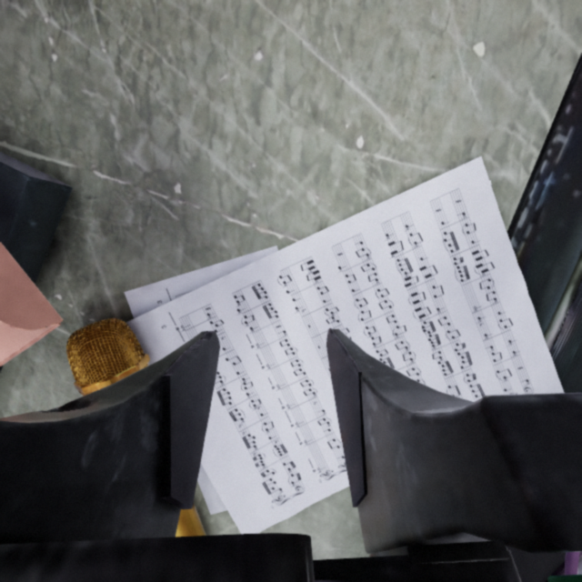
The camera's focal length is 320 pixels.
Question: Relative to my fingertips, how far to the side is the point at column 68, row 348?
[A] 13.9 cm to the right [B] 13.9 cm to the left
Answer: B

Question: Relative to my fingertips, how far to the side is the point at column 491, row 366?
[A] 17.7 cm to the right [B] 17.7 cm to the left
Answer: A

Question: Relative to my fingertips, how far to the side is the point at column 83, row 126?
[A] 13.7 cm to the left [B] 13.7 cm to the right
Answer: A

